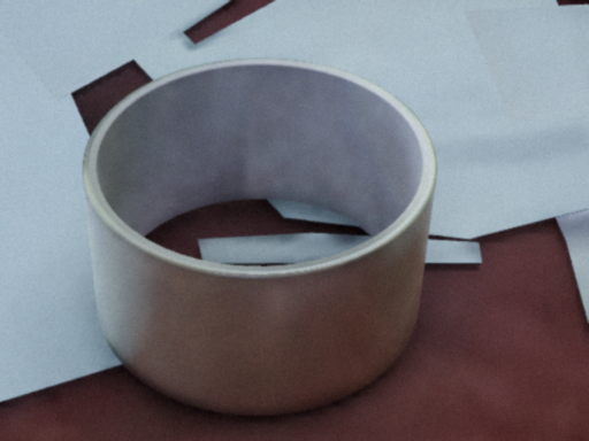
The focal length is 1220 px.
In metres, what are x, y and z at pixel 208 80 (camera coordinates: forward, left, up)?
(0.337, 0.024, 0.038)

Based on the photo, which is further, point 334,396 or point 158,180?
point 158,180

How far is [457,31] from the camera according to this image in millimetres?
435

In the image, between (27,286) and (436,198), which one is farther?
(436,198)

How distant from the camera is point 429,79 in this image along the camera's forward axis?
0.41 m

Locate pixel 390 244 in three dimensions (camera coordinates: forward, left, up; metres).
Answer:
(0.284, -0.022, -0.005)

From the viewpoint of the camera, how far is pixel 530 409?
30.8 cm

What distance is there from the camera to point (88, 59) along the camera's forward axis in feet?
1.40

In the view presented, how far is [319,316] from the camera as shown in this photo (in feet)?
0.94

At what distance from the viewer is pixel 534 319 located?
332 mm

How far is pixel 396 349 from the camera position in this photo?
31.6 cm

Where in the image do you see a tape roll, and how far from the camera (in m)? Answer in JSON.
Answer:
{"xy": [139, 156], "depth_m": 0.338}

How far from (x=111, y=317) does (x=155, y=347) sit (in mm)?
18

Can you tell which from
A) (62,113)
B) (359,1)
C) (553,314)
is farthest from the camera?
(359,1)

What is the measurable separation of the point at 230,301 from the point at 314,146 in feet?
0.27

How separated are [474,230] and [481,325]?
3.5 cm

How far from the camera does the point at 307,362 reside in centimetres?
29.6

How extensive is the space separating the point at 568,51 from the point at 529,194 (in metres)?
0.08
